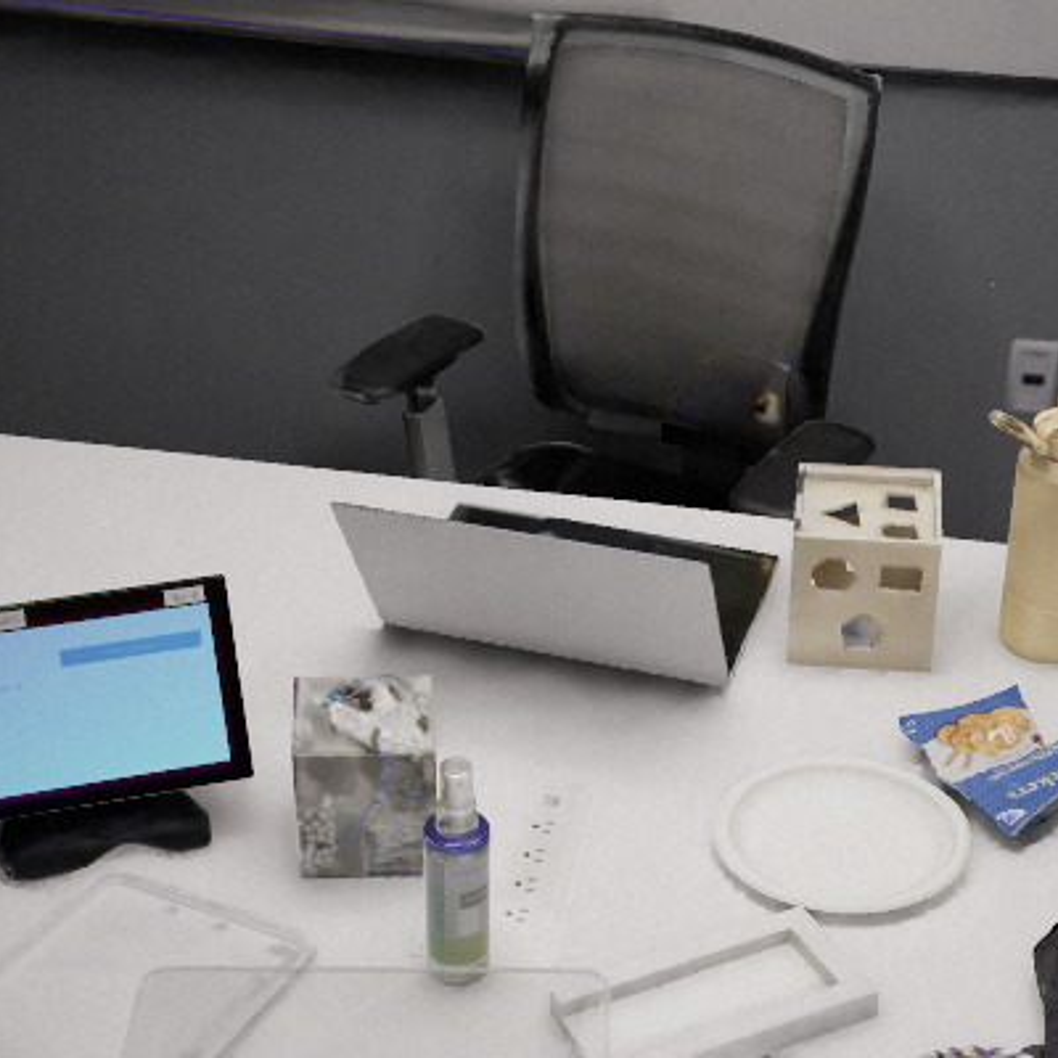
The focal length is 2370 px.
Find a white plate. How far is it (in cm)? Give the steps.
Location: (887, 839)
Edge pixels: (712, 834), (972, 834)
Span in the image = 972 − 712 = 260 px
True span ≈ 21.9 cm
Depth = focal length × true span / span in the image = 2370 × 21.9 / 260 = 199.6 cm
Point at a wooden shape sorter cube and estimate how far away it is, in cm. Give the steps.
Location: (895, 601)
Edge pixels: (791, 563), (938, 571)
Span in the image = √((938 − 791)² + (571 − 563)²) = 147 px
True span ≈ 13.5 cm
Depth = focal length × true span / span in the image = 2370 × 13.5 / 147 = 217.7 cm
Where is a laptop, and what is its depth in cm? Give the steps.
Location: (583, 617)
Edge pixels: (349, 551), (755, 621)
Span in the image = √((755 − 349)² + (621 − 551)²) = 412 px
True span ≈ 40.3 cm
Depth = focal length × true span / span in the image = 2370 × 40.3 / 412 = 231.8 cm
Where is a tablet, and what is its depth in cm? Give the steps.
Location: (62, 704)
Edge pixels: (68, 595), (105, 855)
Span in the image = √((105 − 68)² + (855 − 595)²) = 263 px
True span ≈ 21.8 cm
Depth = focal length × true span / span in the image = 2370 × 21.8 / 263 = 196.4 cm
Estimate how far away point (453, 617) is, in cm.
223.4
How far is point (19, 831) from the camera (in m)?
1.982
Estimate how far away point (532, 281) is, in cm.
313.5
